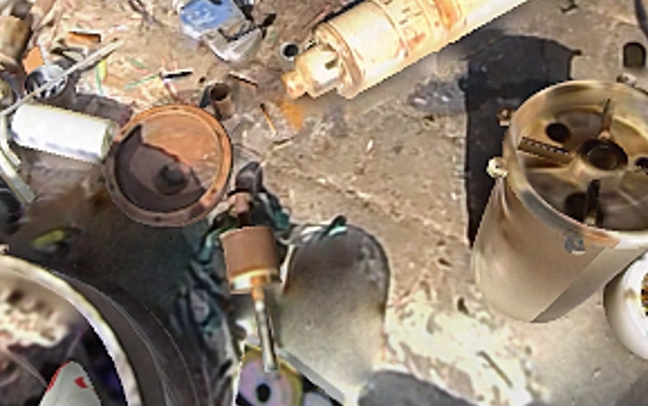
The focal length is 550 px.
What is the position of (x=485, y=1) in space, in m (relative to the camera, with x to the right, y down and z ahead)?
(0.195, -0.250, 0.678)

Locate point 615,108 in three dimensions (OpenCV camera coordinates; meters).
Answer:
(0.241, -0.081, 0.478)

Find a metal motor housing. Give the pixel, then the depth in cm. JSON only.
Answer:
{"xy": [615, 178], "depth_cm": 43.6}

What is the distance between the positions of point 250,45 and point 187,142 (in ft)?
0.525

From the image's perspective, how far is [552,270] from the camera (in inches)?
19.46

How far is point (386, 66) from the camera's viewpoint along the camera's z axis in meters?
0.668

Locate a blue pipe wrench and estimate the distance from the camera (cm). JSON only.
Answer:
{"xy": [207, 16], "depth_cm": 74.2}

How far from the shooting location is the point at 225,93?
690 millimetres

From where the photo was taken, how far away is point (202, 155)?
67.9 centimetres

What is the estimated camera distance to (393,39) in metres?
0.651

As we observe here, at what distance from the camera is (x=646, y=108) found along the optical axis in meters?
0.461

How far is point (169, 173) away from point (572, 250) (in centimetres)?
47.3

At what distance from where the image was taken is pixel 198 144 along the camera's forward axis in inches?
26.87

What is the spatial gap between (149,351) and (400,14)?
469mm

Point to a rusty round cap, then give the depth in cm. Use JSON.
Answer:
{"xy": [160, 160], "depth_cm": 67.8}

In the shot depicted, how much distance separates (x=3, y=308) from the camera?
51.7 centimetres

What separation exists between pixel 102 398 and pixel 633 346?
0.542m
